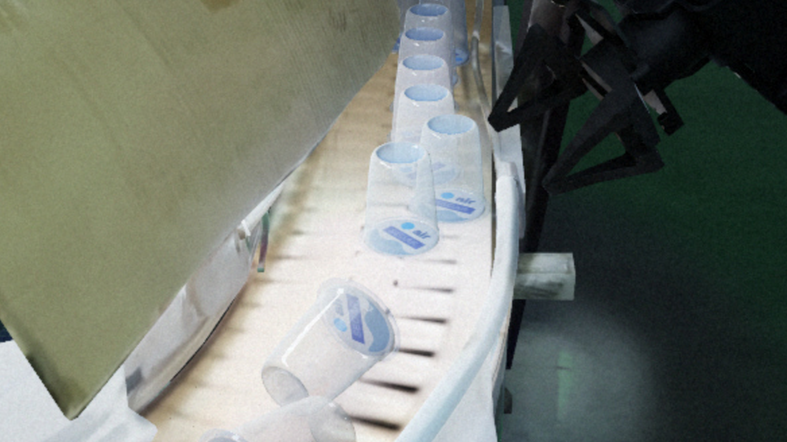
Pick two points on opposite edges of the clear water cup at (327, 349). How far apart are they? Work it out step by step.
True size ≈ 5.9 cm
Edges: (293, 324), (362, 375)
Apparent size = √((362 − 293)² + (375 − 324)²) = 86 px
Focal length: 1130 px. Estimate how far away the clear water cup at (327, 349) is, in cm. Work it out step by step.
Distance = focal length × true size / apparent size = 1130 × 5.9 / 86 = 77.5 cm
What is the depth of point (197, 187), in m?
0.657
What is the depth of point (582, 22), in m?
0.803
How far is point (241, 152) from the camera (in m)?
0.705
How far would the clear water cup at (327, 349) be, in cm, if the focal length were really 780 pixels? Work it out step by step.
Distance = focal length × true size / apparent size = 780 × 5.9 / 86 = 53.5 cm
